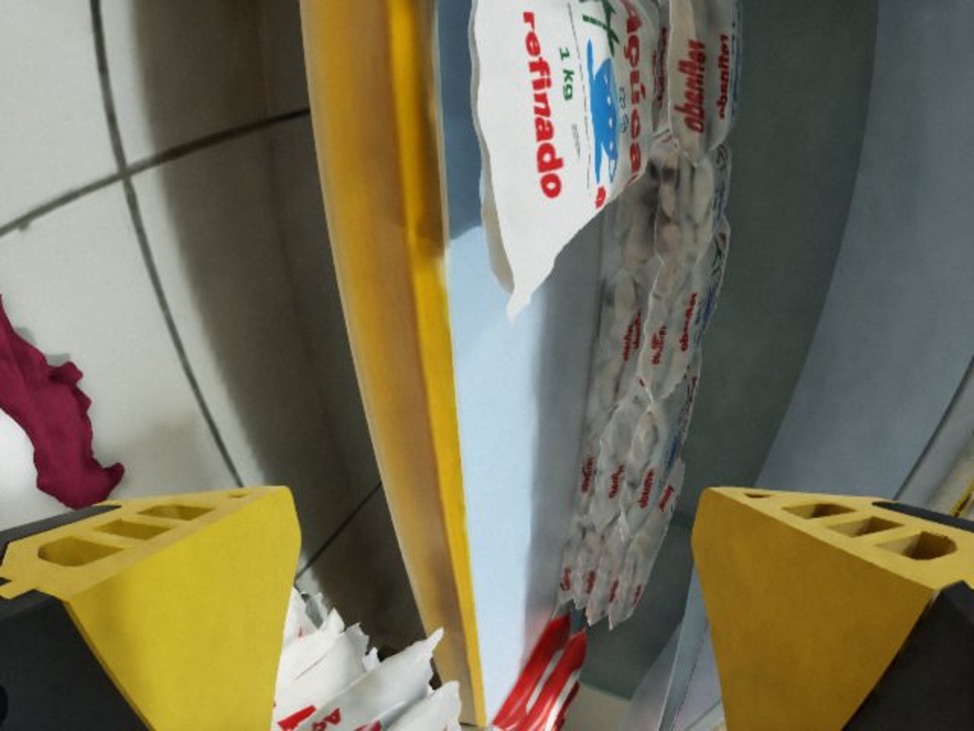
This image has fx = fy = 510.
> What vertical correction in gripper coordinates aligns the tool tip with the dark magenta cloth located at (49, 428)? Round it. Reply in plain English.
The up/down offset of the dark magenta cloth located at (49, 428) from the tool axis, in the tool frame, is 4 cm down.
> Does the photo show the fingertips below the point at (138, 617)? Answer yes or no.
No.
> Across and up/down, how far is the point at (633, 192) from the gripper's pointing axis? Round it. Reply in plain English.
In the gripper frame, pointing the fingers straight at the point at (633, 192) calls for a shift of 12 cm right and 7 cm up.
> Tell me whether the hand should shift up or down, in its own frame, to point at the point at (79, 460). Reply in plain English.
For pointing at the point at (79, 460), the required vertical shift in the gripper's frame is down.
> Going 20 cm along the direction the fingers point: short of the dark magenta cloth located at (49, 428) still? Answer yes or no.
No
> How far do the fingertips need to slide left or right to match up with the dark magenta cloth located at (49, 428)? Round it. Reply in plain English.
Laterally, the dark magenta cloth located at (49, 428) lies away from the gripper tips by 26 cm left.
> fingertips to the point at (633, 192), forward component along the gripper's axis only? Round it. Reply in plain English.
The along-axis distance from the fingertips to the point at (633, 192) works out to 33 cm.
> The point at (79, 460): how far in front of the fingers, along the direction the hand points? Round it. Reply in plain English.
The along-axis distance from the fingertips to the point at (79, 460) works out to 13 cm.
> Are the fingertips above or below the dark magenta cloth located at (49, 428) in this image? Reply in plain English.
In the image, the fingertips are below the dark magenta cloth located at (49, 428).
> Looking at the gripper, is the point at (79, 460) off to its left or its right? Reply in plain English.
To reach the point at (79, 460), the hand has to go left.
